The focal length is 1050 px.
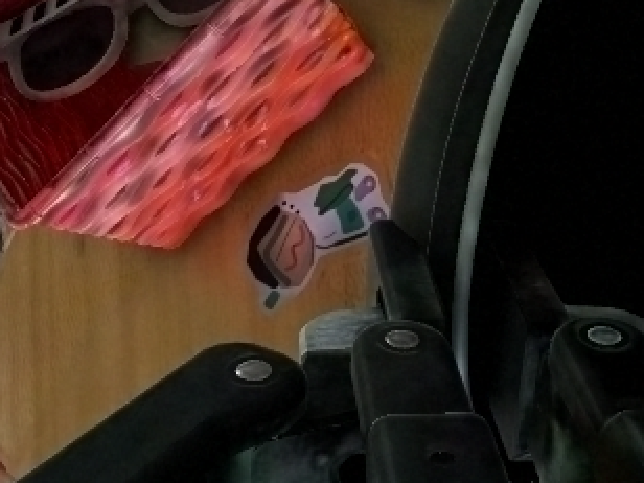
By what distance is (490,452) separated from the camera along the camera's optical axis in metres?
0.10

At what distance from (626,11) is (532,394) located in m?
0.09

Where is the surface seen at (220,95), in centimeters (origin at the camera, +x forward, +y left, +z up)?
(34.9, 3.4, 4.8)

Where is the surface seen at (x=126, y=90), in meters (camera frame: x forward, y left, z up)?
(0.445, 0.083, 0.063)

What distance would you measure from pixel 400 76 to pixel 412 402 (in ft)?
0.94

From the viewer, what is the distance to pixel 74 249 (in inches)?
17.34

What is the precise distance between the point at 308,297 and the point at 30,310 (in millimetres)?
134

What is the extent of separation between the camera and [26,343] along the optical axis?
44.0cm

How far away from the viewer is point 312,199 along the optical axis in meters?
0.39

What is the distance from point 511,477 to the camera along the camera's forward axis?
0.544ft

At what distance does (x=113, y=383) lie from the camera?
0.41m

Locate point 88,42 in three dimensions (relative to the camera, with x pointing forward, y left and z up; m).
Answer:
(0.427, 0.094, 0.080)

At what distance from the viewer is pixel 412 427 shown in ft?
0.33

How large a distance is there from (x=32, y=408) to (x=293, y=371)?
1.103 feet

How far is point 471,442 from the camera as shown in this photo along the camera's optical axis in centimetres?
9.8

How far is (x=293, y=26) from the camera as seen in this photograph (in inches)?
13.57
